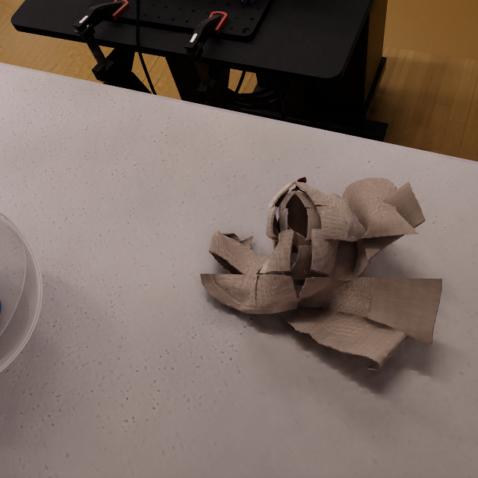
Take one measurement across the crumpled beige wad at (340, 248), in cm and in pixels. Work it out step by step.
Physical size ≈ 15.8 cm
Opposite edges: (303, 332), (372, 177)
Apparent size = √((372 - 303)² + (332 - 177)²) = 170 px
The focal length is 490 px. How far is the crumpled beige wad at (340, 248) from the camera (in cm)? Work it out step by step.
Depth = focal length · physical size / apparent size = 490 · 15.8 / 170 = 45.5 cm
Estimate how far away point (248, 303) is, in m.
0.476
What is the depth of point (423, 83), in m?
1.729
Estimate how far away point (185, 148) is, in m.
0.610
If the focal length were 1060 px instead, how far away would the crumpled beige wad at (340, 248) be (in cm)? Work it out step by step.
Depth = focal length · physical size / apparent size = 1060 · 15.8 / 170 = 98.5 cm
